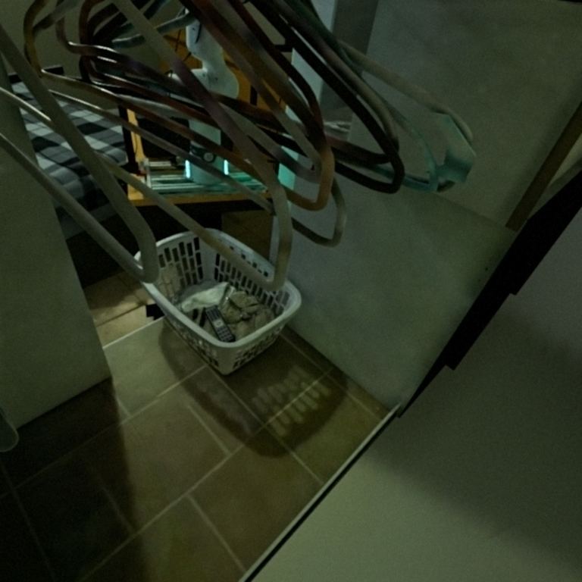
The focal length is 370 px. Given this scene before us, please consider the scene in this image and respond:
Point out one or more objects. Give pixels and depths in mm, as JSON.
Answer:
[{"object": "white laundry basket", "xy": [220, 347], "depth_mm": 1114}, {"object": "clothes hanger", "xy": [285, 229], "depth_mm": 185}]

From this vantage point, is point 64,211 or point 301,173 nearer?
point 301,173

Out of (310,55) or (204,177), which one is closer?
(310,55)

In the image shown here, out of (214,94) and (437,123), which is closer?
(437,123)

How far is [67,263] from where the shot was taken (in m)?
0.93

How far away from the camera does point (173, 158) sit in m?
1.51

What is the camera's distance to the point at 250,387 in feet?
4.29

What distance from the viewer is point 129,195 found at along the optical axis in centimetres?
143.5

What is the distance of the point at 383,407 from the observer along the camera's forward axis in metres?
1.32

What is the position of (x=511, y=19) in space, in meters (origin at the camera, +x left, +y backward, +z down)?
(-0.340, -0.574, -0.418)

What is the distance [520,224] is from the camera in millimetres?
693

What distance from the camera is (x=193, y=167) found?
1.46 m

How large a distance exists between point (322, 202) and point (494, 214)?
620 millimetres

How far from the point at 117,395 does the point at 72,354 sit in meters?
0.22

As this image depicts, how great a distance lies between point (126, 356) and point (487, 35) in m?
1.34

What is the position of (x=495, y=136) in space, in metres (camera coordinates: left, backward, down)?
(-0.360, -0.658, -0.274)

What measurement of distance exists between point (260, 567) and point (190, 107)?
1.04m

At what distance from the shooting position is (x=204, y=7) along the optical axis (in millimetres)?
215
